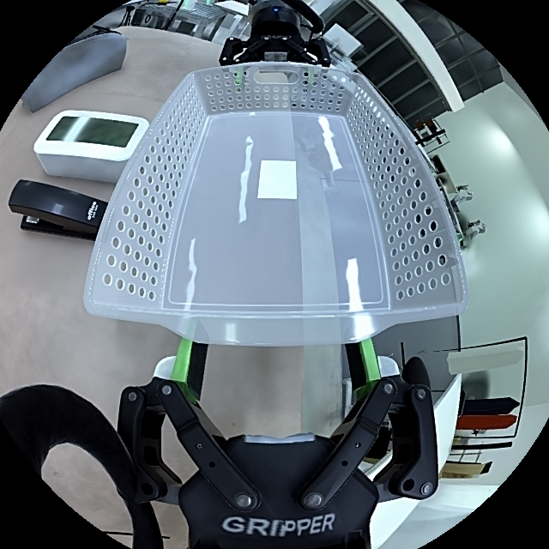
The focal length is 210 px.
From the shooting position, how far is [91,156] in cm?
13.1

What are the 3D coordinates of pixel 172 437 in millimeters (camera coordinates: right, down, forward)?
(-104, 166, 155)

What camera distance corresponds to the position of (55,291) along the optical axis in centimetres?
12.7

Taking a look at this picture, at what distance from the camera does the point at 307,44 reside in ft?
0.57

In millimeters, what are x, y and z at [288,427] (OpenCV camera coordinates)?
(18, 198, 226)

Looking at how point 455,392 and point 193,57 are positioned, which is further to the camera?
point 455,392

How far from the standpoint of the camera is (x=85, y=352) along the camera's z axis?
0.13 m

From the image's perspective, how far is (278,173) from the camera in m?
0.19

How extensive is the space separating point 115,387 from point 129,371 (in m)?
0.02

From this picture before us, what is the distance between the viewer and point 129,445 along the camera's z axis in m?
0.06

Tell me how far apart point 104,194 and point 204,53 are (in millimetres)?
509

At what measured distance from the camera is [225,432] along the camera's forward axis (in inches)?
7.30

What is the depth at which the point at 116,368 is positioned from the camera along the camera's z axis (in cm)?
14.8

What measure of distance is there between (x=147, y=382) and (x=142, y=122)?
10.89 inches

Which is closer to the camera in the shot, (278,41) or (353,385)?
(353,385)

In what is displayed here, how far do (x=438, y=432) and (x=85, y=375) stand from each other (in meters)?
1.13

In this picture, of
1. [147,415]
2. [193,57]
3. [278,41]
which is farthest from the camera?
[193,57]
